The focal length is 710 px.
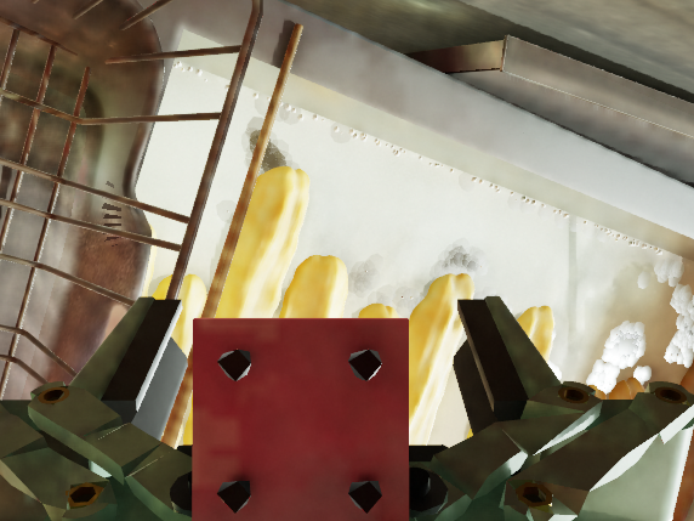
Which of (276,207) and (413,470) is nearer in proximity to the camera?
(413,470)

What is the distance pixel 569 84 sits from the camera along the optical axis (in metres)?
0.463

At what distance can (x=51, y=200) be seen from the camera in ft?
1.234

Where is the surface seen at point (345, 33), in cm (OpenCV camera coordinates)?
(-0.1, -14.4, 45.2)

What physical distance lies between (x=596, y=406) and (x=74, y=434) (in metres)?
0.100

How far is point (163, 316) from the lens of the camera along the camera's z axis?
186mm

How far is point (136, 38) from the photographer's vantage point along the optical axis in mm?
341

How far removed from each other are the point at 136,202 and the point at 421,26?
1.204ft

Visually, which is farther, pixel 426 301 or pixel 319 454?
pixel 426 301

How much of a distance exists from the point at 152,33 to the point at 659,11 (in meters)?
0.285

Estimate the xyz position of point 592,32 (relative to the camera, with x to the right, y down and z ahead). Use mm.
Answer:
(165, -153, 480)

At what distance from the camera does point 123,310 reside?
0.408 meters

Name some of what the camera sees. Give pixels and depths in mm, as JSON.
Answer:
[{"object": "brown wire basket", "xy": [178, 270], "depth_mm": 283}, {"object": "long wooden stick", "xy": [240, 211], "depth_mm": 439}, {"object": "fryer oil vat", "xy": [444, 126], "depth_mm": 496}]

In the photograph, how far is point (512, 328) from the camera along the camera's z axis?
180mm

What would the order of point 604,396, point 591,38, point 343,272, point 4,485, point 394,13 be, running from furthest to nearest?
point 604,396 → point 343,272 → point 394,13 → point 591,38 → point 4,485

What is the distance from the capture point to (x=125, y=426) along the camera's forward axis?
0.132m

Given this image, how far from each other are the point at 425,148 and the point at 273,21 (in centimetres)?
20.7

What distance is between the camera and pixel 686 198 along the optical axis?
60.6 cm
